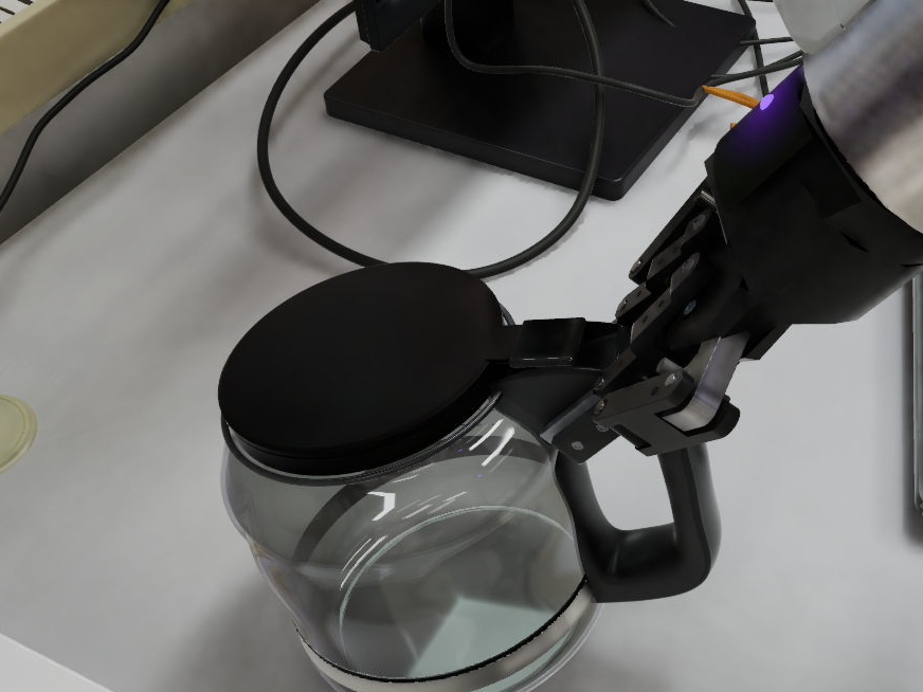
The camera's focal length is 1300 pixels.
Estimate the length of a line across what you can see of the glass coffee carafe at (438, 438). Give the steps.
Physical size ≈ 19.2 cm
Opposite edges: (336, 275), (573, 655)
Size in the image = sqrt((573 - 336)^2 + (655 - 275)^2) = 448 px
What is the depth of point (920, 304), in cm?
73.9
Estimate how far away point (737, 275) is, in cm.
42.4
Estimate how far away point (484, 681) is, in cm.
54.7
